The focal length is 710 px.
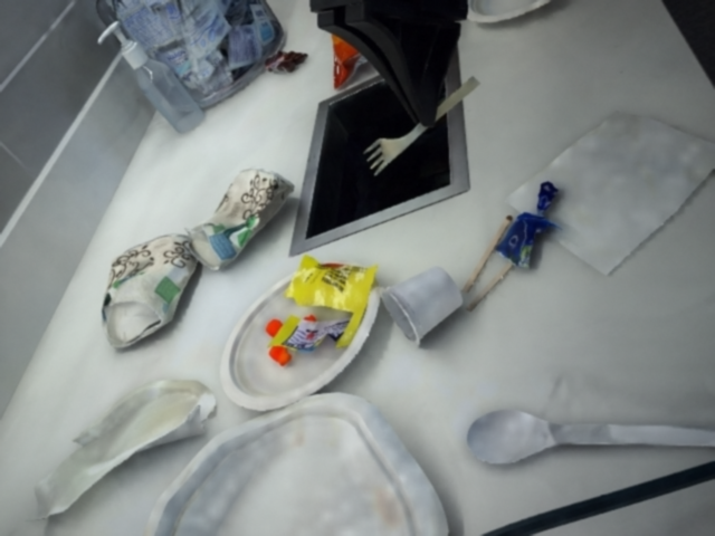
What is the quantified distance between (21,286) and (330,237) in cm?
40.3

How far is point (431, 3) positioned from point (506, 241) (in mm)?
182

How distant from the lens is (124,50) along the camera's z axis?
0.994 m

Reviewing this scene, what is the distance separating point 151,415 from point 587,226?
15.59 inches

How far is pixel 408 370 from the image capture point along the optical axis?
0.509m

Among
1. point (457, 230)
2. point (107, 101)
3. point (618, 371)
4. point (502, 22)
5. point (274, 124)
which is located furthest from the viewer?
point (107, 101)

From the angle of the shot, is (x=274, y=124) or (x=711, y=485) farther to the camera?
(x=274, y=124)

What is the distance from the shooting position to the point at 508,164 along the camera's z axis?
0.614m

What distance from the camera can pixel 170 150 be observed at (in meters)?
1.045

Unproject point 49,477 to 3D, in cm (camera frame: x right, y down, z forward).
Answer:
(-26.1, 17.8, 60.3)

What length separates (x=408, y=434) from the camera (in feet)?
1.539

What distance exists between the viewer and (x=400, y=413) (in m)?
0.485

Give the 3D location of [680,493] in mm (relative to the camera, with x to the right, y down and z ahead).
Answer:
(163, 113, 358)

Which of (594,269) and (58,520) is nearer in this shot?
(594,269)

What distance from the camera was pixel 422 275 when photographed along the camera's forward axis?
0.512 meters

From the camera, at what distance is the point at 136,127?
1.137 m

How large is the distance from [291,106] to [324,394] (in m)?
0.531

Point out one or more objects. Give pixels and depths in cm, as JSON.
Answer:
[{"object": "plastic fork", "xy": [396, 145], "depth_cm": 54.6}, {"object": "crumpled white plate", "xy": [181, 418], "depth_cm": 59.8}, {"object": "small plastic cup", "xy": [420, 315], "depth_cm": 49.6}, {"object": "white paper napkin", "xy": [664, 162], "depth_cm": 51.6}, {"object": "plastic spoon", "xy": [518, 442], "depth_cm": 42.1}]
